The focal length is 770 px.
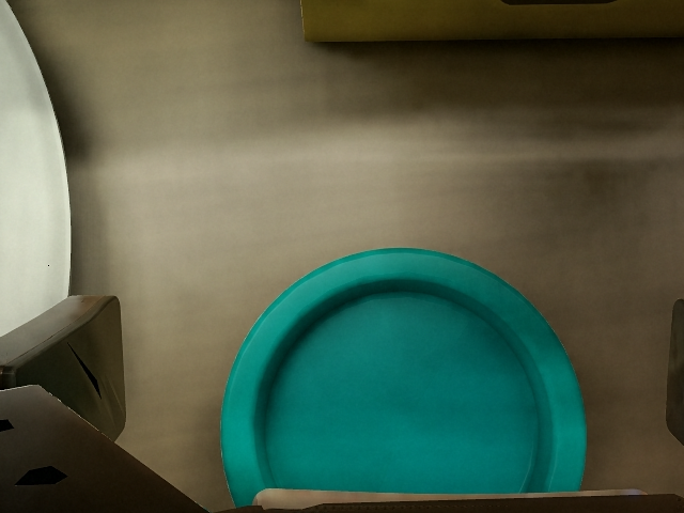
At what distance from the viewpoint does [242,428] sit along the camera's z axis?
107 millimetres

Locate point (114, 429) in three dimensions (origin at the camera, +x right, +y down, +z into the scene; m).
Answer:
(-0.034, 0.026, 0.114)

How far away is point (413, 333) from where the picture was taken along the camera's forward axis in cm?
11.5

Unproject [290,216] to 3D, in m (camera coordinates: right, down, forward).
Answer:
(-0.011, -0.009, 0.169)

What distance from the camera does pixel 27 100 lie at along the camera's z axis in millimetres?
154

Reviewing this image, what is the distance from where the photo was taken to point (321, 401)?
0.113m

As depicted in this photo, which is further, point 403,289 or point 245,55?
point 245,55

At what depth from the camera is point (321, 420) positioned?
0.367ft

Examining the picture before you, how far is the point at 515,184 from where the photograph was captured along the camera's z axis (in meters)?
0.171

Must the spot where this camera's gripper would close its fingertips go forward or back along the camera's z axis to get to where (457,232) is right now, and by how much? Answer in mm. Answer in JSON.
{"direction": "forward", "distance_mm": 38}

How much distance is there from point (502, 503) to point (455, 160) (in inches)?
4.90

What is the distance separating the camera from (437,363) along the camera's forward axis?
11.4cm

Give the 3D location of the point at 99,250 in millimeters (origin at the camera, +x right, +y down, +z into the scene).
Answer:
(-53, -1, 168)

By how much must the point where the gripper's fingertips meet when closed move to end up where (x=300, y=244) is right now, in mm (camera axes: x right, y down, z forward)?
(-17, -17, 37)

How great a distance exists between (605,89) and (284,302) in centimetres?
10.4

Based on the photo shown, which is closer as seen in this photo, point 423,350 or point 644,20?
point 423,350

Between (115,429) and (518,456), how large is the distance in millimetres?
60

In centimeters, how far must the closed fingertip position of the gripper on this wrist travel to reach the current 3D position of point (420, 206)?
4.7

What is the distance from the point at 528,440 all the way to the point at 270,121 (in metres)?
0.095

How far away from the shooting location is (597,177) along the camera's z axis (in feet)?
0.562

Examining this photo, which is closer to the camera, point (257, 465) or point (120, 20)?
point (257, 465)

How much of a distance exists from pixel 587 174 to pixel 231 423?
0.104m

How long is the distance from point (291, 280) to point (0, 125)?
0.066 m

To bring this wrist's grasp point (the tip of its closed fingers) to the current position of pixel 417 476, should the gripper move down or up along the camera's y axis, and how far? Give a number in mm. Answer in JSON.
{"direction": "down", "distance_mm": 17}

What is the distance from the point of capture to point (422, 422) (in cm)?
11.2
